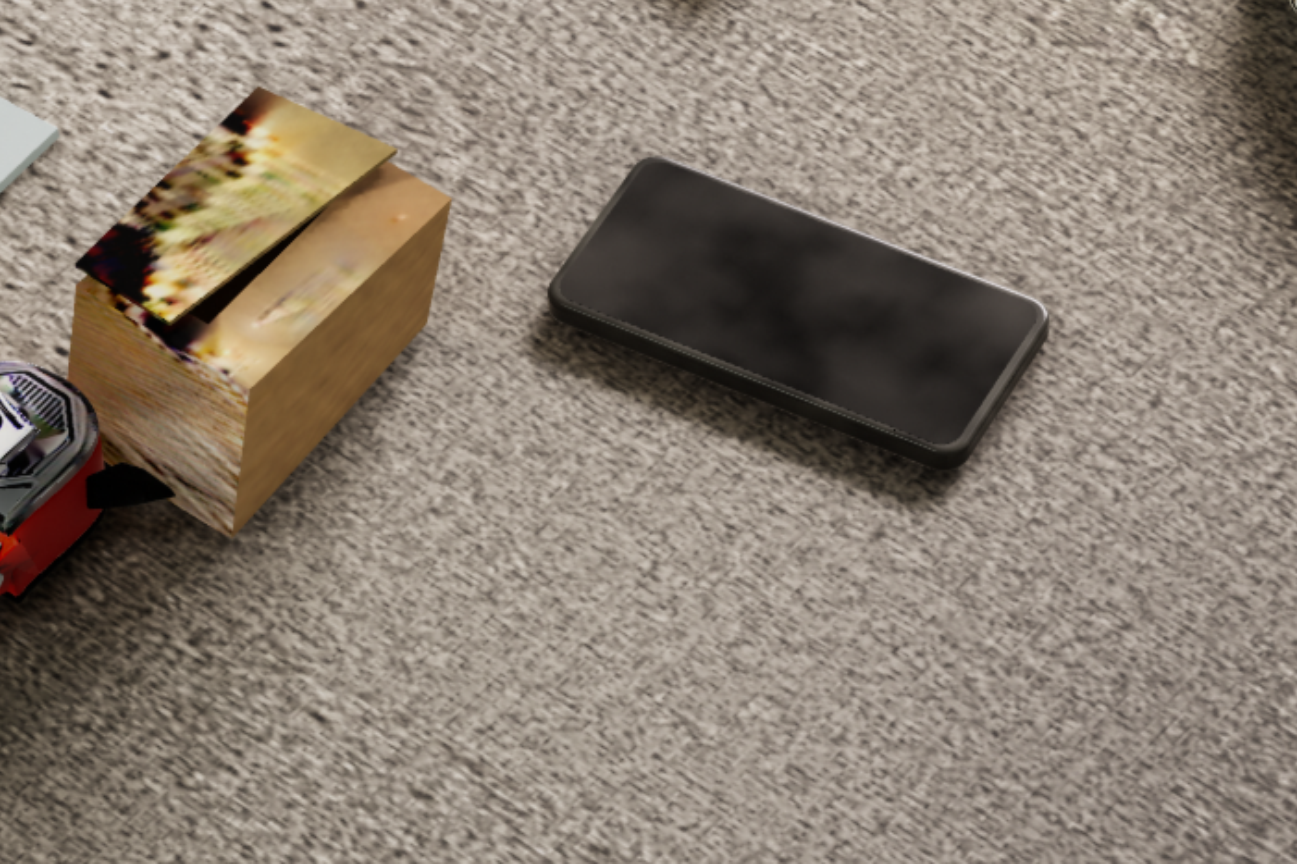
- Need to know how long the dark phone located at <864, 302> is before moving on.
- 0.5 feet
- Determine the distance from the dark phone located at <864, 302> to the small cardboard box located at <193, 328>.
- 0.7 feet
